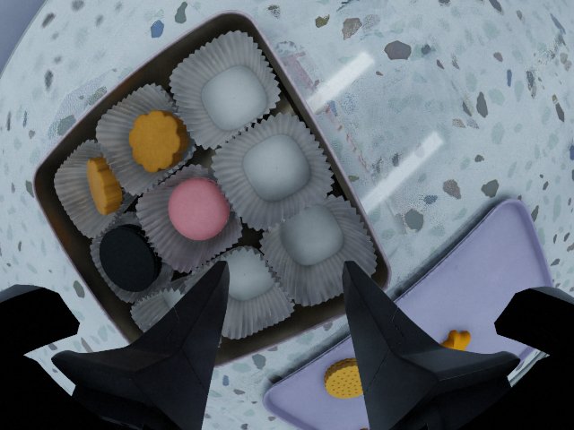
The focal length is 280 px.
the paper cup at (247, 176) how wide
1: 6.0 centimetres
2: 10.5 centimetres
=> 1
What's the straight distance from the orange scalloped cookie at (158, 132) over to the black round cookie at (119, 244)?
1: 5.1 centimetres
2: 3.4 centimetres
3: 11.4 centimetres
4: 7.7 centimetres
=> 4
